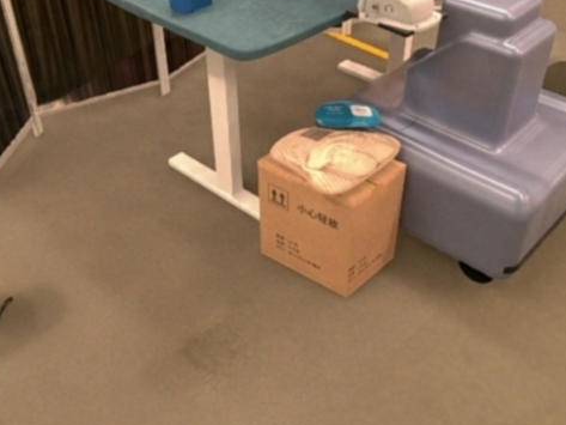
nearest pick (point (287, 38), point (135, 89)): point (287, 38)
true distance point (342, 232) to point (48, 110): 4.7 feet
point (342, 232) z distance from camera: 5.8 feet
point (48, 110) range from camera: 8.4 feet
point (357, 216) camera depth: 5.7 feet
